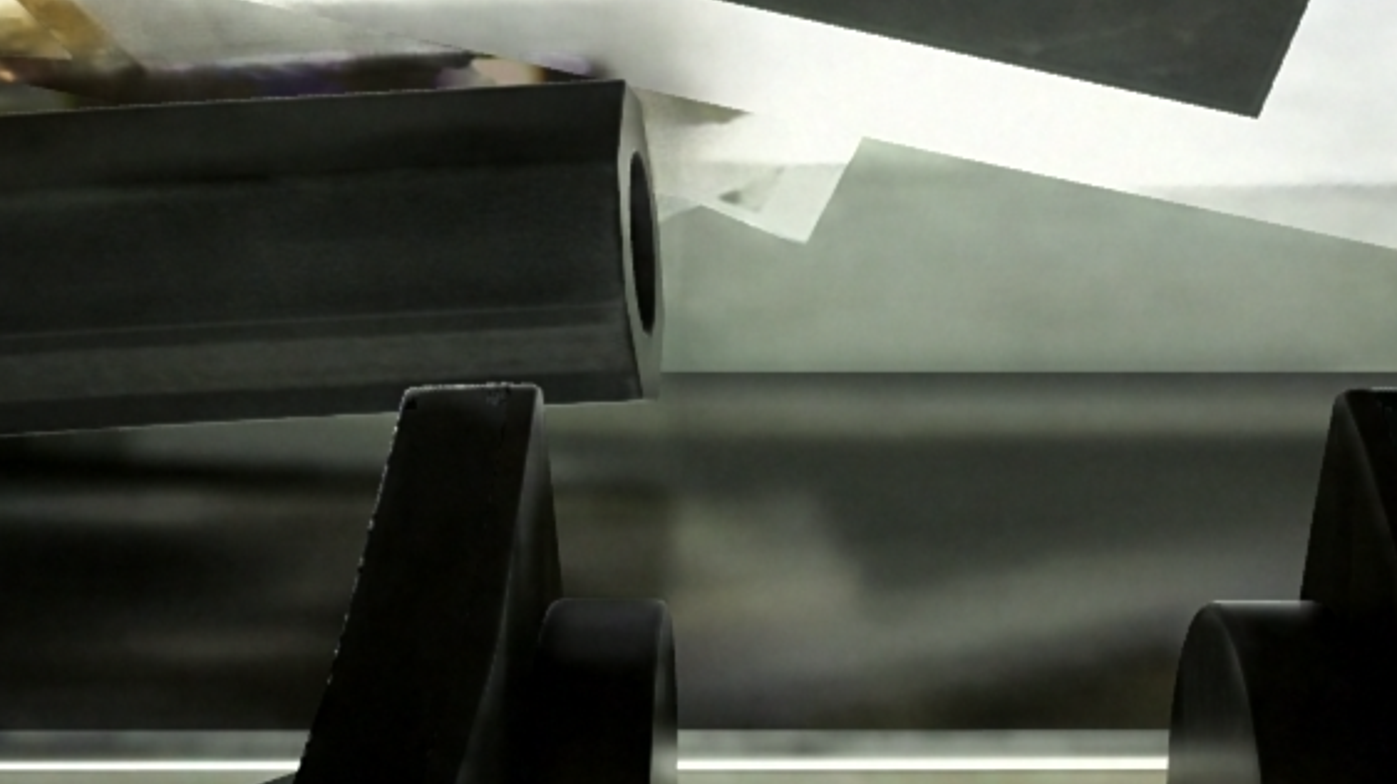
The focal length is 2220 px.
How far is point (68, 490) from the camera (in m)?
0.29
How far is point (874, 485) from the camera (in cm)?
29.1
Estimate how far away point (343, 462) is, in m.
0.29
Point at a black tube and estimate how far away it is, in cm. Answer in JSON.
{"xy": [70, 323], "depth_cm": 26.0}
